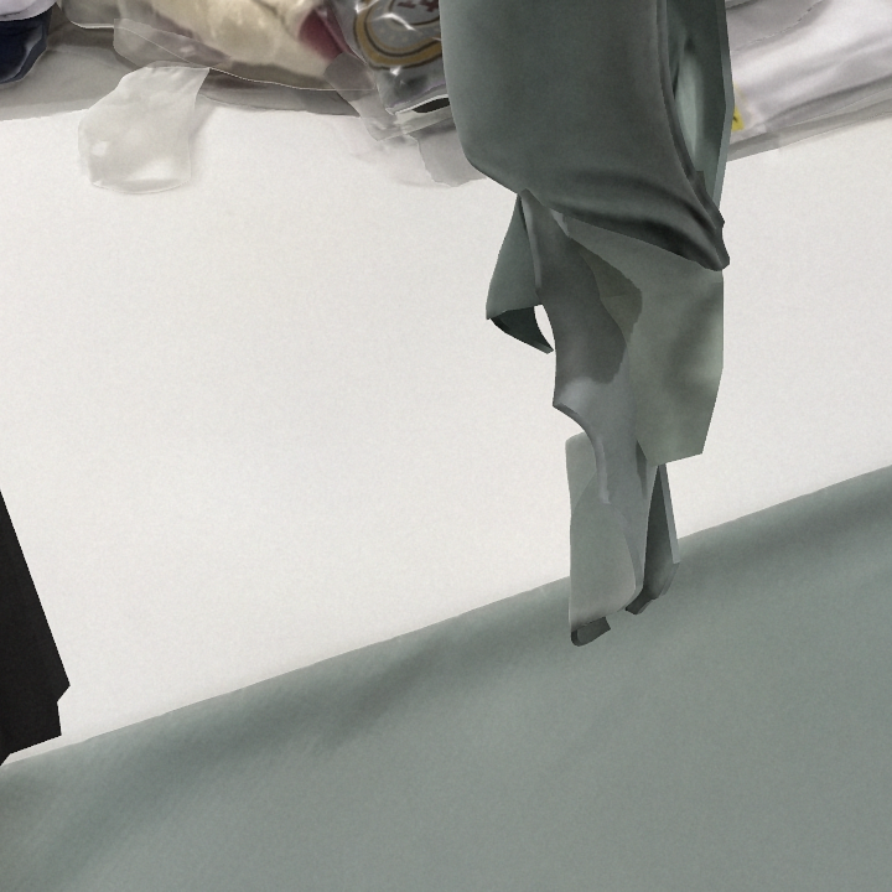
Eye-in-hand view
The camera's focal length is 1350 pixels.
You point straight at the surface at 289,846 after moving 7.3 cm to the left and 19.4 cm down.
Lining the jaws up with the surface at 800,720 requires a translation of 4.8 cm to the right and 18.3 cm down.
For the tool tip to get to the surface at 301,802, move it 7.2 cm to the left, 19.0 cm down and 18.3 cm forward.
